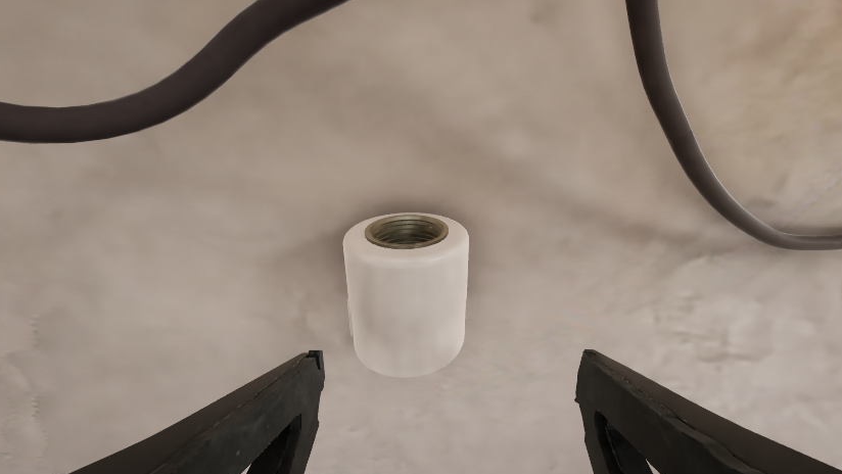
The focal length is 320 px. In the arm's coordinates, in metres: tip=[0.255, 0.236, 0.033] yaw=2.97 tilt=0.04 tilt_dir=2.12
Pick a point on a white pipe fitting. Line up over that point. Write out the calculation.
White pipe fitting: at (424, 314)
Spot straight below the gripper: (446, 320)
Gap right in the picture ≈ -0.007 m
Gap up in the picture ≈ 0.006 m
Picture right, in the arm's axes = (cos(yaw), sin(yaw)) = (cos(2.97), sin(2.97)) = (-0.985, 0.171)
Picture up, in the arm's axes = (-sin(yaw), cos(yaw)) = (-0.171, -0.985)
Move = gap right * picture right + gap up * picture up = -0.007 * (-0.985, 0.171) + 0.006 * (-0.171, -0.985) = (0.006, -0.007) m
New position = tip + move = (0.255, 0.236) + (0.006, -0.007) = (0.261, 0.229) m
Length of the move = sqrt(0.006^2 + (-0.007)^2) = 0.009 m
Lined up to begin with (within 0.02 m)? 0.009 < 0.02, so yes
